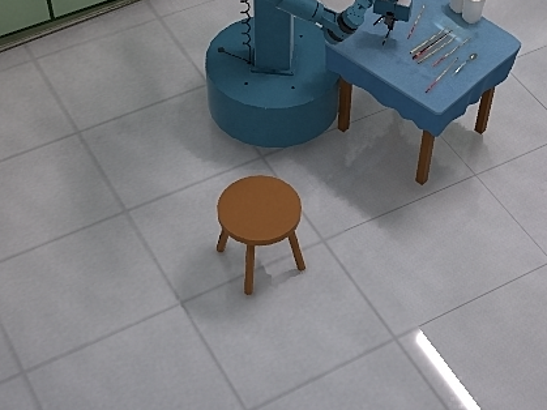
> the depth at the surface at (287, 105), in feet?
13.2
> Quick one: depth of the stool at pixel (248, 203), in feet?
12.1
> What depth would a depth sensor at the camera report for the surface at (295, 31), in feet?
14.1
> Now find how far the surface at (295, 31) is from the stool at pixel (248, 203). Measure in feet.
3.1
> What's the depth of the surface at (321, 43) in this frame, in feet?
14.0
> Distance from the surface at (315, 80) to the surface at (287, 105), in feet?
0.6
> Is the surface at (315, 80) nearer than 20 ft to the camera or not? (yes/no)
yes
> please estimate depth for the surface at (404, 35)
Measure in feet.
13.0
